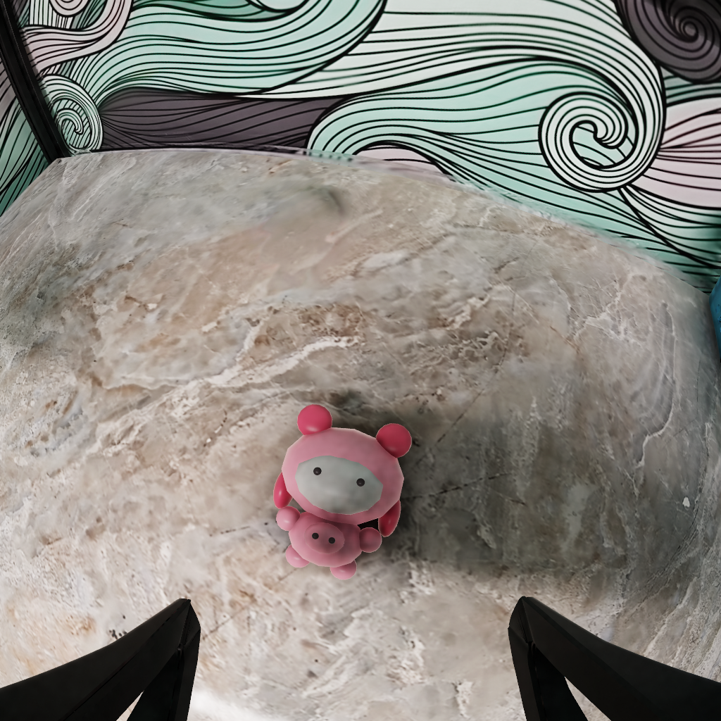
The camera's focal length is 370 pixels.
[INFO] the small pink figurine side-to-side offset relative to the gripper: 15mm to the left
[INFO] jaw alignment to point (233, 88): 126mm to the left; 306mm up
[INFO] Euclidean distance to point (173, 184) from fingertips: 379mm
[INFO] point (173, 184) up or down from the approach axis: up
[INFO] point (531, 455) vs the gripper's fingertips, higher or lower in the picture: higher
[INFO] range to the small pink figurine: 142mm
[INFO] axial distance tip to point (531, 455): 109mm
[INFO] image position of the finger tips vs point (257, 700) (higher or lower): higher
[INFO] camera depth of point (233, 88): 293mm
